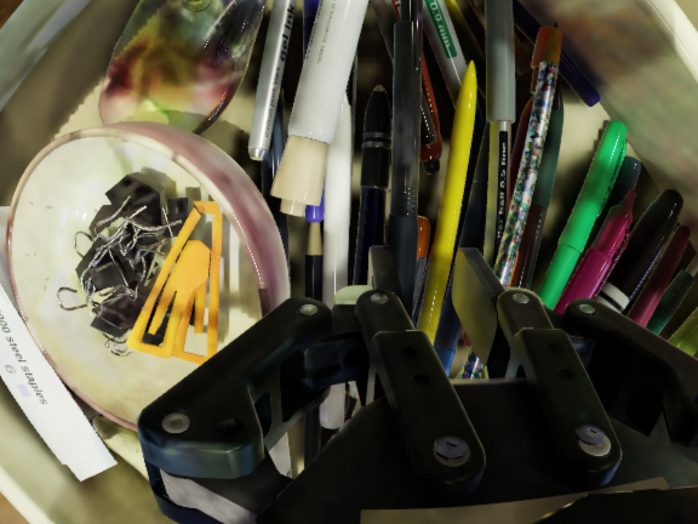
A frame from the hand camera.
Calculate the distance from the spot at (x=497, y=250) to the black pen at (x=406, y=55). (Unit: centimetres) roughly 8cm
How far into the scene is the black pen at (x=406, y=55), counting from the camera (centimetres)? roughly 15cm
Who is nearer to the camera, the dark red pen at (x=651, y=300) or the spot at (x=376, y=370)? the spot at (x=376, y=370)
